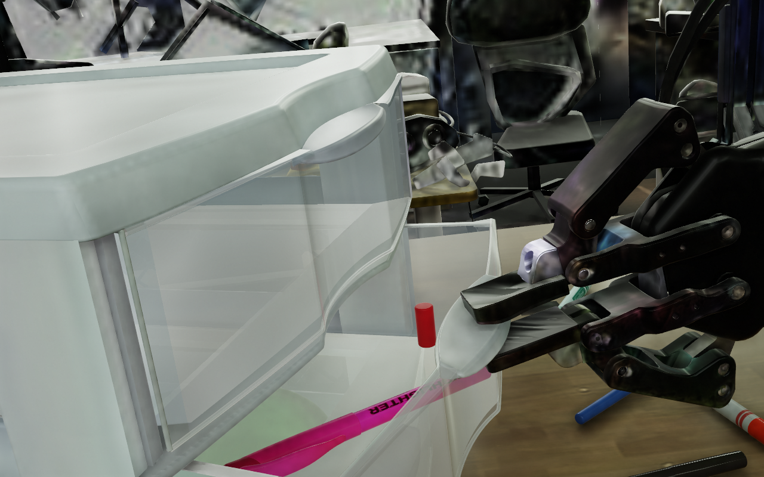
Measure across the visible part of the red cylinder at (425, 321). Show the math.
Real size ≈ 2.5 cm
Opposite edges: (423, 302), (428, 347)
Size in the image = √((428 - 423)² + (347 - 302)²) = 45 px
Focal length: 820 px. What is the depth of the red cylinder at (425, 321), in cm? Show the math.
Depth = focal length × real size / size in the image = 820 × 2.5 / 45 = 45.6 cm
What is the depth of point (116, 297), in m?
0.223
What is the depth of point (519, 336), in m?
0.326
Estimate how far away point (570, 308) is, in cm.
33.6
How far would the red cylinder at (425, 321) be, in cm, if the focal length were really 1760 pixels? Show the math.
Depth = focal length × real size / size in the image = 1760 × 2.5 / 45 = 97.8 cm
